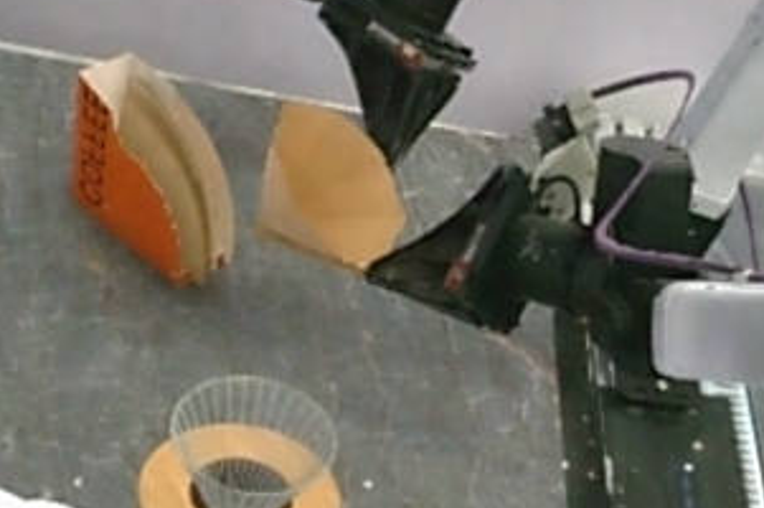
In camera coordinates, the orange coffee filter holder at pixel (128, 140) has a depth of 1.43 meters.
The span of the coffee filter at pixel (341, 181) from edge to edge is 0.10 meters.
